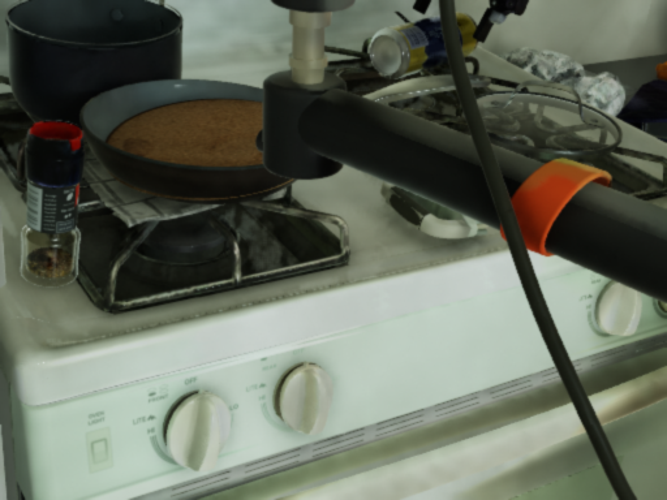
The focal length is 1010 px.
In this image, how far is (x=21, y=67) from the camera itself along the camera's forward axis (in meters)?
0.92

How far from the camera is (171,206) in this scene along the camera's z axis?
81.3 cm

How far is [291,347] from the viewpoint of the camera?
77.5cm

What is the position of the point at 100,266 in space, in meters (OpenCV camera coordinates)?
(-0.194, 0.014, 0.844)

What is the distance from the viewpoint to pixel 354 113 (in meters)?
0.37

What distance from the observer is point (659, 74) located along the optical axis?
1.88 m

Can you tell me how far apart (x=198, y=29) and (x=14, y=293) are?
591 millimetres

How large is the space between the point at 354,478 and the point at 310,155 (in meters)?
0.46

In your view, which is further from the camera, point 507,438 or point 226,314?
point 507,438

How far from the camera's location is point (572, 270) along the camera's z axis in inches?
35.97

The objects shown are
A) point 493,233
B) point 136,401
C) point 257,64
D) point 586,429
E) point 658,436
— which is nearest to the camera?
point 586,429

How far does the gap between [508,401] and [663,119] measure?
0.83 metres

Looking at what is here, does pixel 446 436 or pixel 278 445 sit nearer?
pixel 278 445

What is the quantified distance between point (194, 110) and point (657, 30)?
1384 millimetres

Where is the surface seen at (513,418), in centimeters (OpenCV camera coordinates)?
(16.8, 15.8, 94.5)

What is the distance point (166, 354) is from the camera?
719mm

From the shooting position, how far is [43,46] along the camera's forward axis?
2.922 feet
